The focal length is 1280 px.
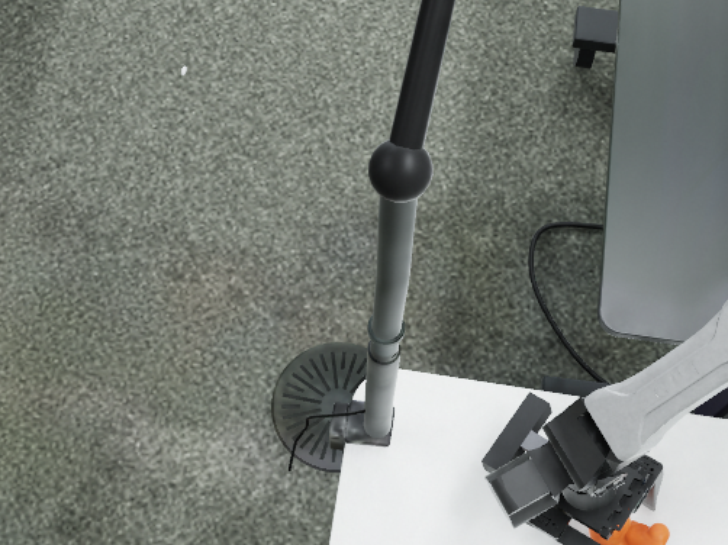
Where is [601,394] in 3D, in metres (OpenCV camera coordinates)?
(0.207, 0.107, 1.111)

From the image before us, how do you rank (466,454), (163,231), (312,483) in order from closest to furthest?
(466,454)
(312,483)
(163,231)

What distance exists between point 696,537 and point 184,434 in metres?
0.93

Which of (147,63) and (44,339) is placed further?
(147,63)

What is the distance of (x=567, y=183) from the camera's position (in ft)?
7.29

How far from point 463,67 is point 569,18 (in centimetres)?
22.3

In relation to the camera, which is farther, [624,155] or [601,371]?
[601,371]

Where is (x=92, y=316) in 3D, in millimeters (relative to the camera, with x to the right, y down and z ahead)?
(-445, 73, 2109)

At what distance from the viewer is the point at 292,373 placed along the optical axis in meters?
2.08

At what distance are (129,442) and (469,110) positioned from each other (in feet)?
2.69

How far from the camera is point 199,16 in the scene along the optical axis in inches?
91.16

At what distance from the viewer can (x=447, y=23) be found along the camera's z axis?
2.441 ft

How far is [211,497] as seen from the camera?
6.593 feet

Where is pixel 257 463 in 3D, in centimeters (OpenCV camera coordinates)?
(-16.9, 30.2, 203.1)

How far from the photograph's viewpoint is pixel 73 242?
215.4 centimetres

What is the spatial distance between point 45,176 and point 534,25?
2.976 feet

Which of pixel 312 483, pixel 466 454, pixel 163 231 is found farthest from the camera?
pixel 163 231

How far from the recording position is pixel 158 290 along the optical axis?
6.984 ft

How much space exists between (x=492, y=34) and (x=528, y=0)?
9.9 cm

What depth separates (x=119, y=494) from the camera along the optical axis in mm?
2007

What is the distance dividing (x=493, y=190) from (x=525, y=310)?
22.4 centimetres

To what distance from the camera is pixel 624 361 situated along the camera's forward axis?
83.05 inches

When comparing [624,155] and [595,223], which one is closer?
[624,155]
